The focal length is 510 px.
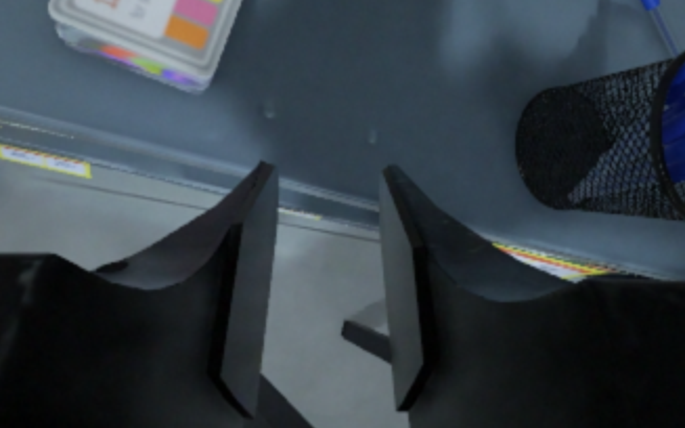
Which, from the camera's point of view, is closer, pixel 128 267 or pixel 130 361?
pixel 130 361

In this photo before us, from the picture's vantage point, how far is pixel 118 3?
0.645 ft

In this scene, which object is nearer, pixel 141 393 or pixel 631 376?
pixel 631 376

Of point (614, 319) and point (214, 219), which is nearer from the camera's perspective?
point (614, 319)

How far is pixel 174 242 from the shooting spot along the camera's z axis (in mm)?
90

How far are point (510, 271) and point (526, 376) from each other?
0.102 feet

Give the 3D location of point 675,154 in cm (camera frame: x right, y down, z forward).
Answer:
(15.4, -2.9, 25.3)

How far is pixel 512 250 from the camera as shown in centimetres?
38.9

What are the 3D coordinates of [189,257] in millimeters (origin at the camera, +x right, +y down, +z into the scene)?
(-26, 7, 83)

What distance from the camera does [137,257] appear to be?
0.082 meters

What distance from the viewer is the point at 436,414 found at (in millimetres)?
91

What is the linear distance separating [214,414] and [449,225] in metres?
0.055

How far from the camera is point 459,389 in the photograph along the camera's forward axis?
73mm

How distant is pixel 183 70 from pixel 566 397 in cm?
20.7

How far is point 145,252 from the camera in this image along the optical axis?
84 millimetres

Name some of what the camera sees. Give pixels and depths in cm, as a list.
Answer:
- round black mesh pen holder (533,168): 34.1 cm

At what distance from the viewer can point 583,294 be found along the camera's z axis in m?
0.037
